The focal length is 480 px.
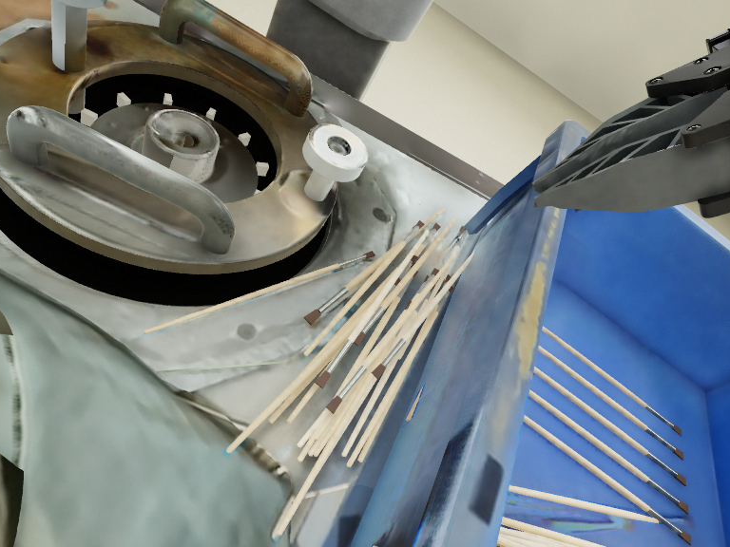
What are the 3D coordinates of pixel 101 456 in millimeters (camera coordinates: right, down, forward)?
(-108, 75, 198)

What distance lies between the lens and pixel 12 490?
17.1 centimetres

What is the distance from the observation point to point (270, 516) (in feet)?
0.763

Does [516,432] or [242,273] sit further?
[242,273]

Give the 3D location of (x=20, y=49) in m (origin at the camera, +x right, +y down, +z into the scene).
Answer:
(-0.207, -0.134, 0.290)

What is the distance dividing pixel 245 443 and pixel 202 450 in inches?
1.02

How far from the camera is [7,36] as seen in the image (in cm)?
33.7

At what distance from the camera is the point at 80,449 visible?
7.68 inches

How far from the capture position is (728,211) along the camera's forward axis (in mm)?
173

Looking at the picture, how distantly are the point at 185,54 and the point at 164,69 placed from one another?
2.3cm

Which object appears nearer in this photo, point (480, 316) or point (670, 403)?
point (480, 316)

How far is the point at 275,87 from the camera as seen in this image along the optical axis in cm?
38.5

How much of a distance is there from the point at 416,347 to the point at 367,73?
319mm

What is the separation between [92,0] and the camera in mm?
261

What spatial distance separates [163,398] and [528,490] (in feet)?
0.755

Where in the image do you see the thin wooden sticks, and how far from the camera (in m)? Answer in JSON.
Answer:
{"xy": [415, 307], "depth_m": 0.345}

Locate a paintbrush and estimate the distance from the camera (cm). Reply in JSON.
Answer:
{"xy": [635, 397], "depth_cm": 41.1}

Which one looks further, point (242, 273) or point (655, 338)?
point (655, 338)

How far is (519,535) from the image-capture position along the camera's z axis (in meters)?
0.274
